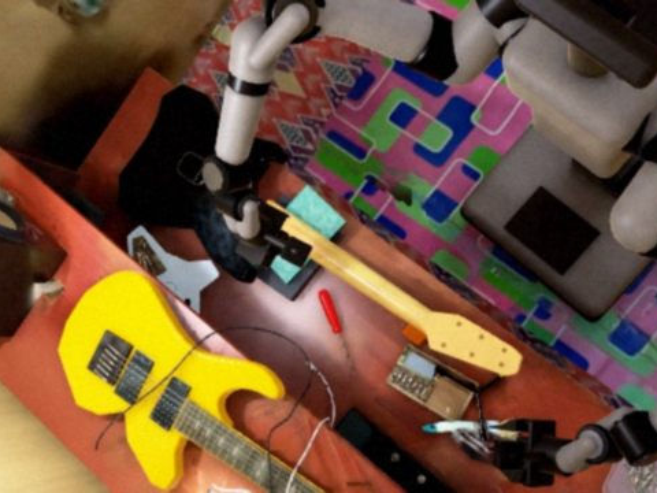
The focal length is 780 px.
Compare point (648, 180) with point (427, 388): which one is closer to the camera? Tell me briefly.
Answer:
Should be point (648, 180).
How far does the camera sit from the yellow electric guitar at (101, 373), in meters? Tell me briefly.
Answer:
1.36 meters, roughly.
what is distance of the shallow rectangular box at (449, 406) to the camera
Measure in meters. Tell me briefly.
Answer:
Roughly 1.49 meters.
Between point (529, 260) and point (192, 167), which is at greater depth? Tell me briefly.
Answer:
The more distant is point (529, 260).
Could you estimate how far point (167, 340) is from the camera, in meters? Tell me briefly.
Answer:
I'd estimate 1.34 meters.
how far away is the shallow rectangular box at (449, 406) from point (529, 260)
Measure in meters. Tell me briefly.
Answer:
Approximately 0.73 meters.
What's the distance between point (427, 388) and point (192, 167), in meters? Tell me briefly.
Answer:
0.66 meters
